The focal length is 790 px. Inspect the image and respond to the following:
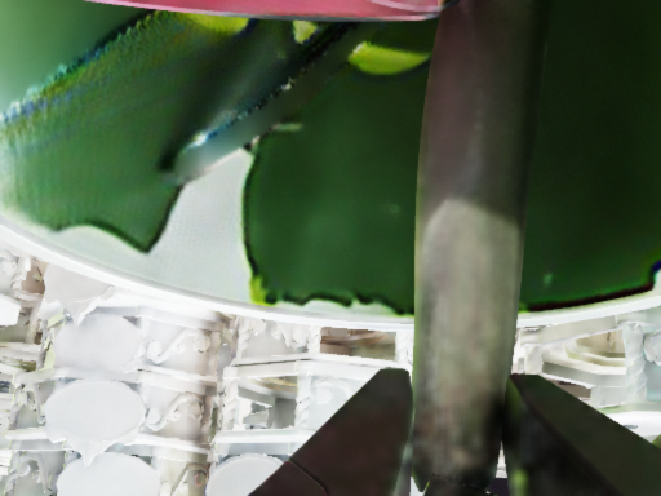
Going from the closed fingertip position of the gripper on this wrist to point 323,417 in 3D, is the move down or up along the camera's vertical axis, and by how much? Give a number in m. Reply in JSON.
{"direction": "down", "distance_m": 0.058}

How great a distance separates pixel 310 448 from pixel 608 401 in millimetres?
317

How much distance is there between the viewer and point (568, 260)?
199 mm

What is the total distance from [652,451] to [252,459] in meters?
0.315

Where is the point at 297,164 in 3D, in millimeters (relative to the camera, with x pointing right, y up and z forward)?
(-9, 23, 218)

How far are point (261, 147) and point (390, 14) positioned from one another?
3.27 inches

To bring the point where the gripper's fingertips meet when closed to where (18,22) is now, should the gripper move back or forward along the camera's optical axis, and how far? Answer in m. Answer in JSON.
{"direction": "forward", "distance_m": 0.041}

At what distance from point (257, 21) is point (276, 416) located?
0.992ft

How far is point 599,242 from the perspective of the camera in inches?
7.62

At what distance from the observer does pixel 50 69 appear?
0.165 metres

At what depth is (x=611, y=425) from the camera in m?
0.086

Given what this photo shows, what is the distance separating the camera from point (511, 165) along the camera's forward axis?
0.121 metres

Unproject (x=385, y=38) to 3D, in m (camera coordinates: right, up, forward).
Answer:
(0.016, 0.060, 0.227)

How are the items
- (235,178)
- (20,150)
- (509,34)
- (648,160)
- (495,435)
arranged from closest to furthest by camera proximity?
(495,435), (509,34), (20,150), (648,160), (235,178)

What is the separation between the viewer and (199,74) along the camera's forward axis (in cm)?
20.5

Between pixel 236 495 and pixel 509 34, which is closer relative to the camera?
pixel 509 34

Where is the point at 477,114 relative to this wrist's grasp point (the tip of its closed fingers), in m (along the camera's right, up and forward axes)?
(0.007, 0.043, 0.015)

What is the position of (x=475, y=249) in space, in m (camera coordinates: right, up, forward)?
(0.021, 0.000, 0.116)

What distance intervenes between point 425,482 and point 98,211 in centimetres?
10.9

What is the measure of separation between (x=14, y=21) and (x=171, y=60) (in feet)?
0.176

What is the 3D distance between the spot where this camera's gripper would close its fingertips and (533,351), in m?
0.202

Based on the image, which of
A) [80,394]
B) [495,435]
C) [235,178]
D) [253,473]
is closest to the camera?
[495,435]

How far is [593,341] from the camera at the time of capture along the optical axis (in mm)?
372

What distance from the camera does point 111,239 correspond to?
0.187 metres

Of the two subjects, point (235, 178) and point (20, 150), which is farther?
point (235, 178)

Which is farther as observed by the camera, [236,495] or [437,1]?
[236,495]

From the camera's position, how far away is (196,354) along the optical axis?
453 millimetres
